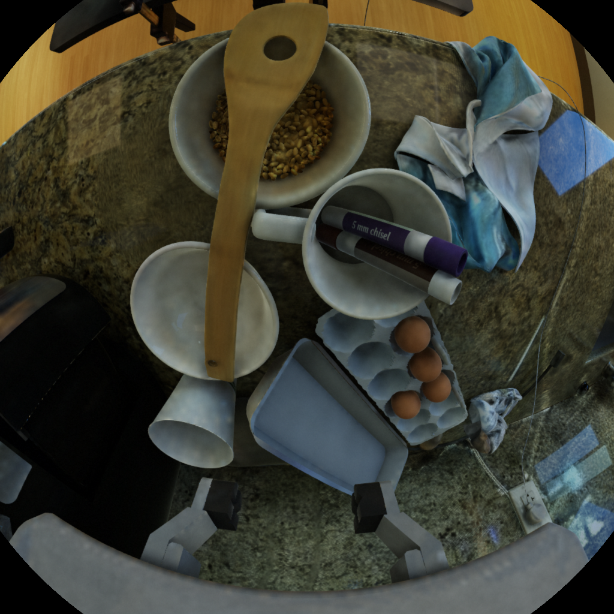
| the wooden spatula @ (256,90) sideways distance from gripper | left by 1.0 inches |
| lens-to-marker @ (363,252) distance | 7.0 inches |
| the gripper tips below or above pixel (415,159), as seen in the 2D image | below |
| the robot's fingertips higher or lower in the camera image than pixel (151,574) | higher |
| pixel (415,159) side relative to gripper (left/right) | right |
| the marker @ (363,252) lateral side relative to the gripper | right |
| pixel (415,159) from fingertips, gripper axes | right by 3.9 inches; up by 6.4 inches; forward by 6.2 inches |
